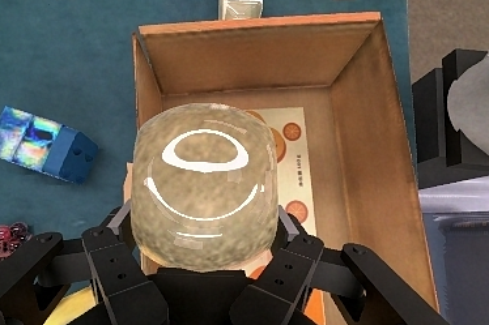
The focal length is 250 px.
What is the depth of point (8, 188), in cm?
34.6
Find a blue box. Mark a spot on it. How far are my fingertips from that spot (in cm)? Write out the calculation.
Where the fingertips would meet: pixel (204, 215), depth: about 15.4 cm
Blue box: pixel (47, 144), depth: about 29.1 cm
Ahead = object depth - fingertip depth = 29.1 - 15.4 = 13.7 cm
Right of the fingertips: about -18.4 cm
Down from the fingertips: about -7.2 cm
Distance = sqrt(ahead^2 + right^2 + down^2) = sqrt(13.7^2 + (-18.4)^2 + (-7.2)^2) = 24.0 cm
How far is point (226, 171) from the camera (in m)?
0.12
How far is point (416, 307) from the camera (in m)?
0.07
